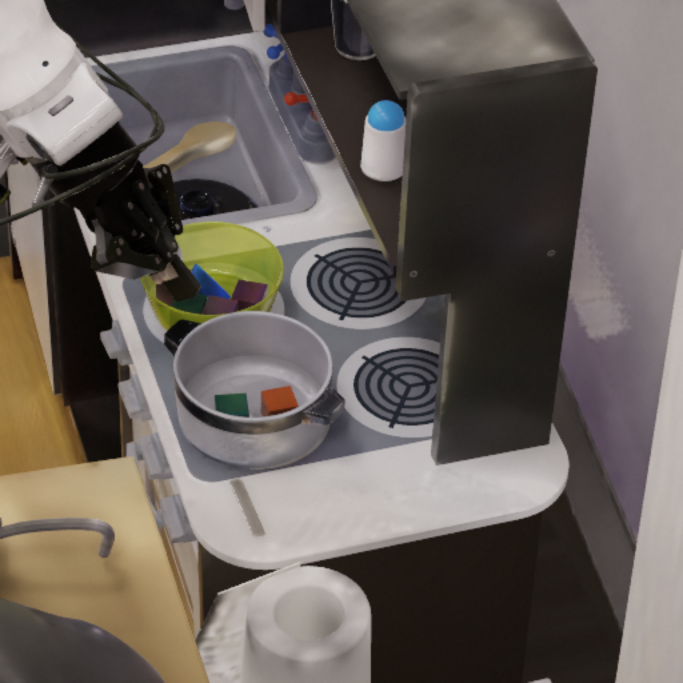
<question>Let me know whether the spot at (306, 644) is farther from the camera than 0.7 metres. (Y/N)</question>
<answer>Y</answer>
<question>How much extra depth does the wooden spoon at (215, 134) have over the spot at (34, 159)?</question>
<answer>around 0.43 metres</answer>
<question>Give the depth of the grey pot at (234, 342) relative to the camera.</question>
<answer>around 1.96 metres</answer>
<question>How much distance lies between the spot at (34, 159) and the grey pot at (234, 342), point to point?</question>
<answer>around 0.22 metres</answer>
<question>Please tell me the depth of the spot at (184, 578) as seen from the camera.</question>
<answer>around 2.06 metres</answer>
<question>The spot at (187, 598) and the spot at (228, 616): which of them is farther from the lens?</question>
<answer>the spot at (187, 598)</answer>
